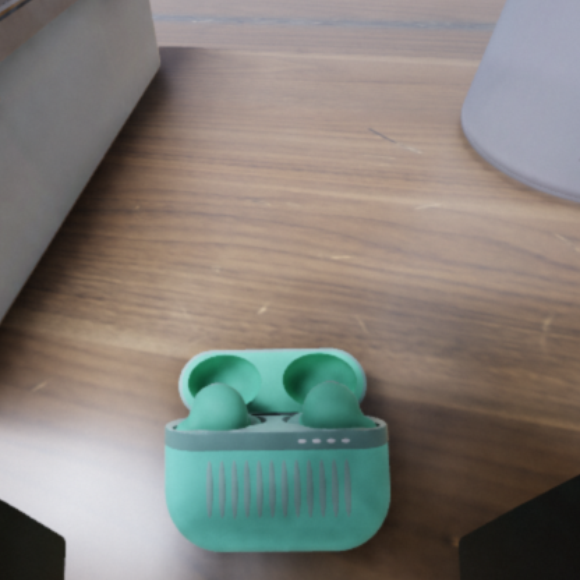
the spot at (455, 172) left-right offset relative to the gripper:
right: 11 centimeters
the earbud seen at (229, 403) observed depth:
8 centimeters
the spot at (333, 352) left-right relation to gripper:
right
TCP to the spot at (455, 172) along tool axis:
11 centimeters
